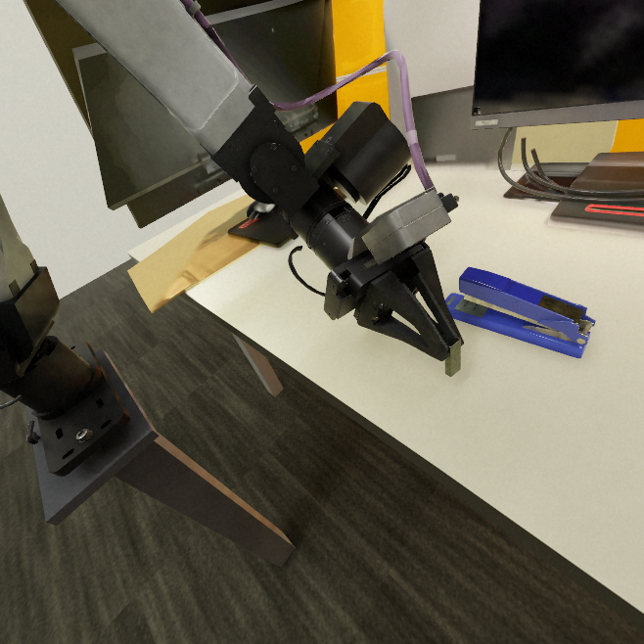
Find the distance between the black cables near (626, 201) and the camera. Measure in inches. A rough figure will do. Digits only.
14

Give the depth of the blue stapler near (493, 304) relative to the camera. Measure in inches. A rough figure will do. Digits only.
11

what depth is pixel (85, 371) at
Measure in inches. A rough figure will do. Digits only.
13

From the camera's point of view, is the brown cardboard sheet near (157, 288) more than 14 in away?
yes

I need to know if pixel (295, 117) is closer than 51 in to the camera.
yes

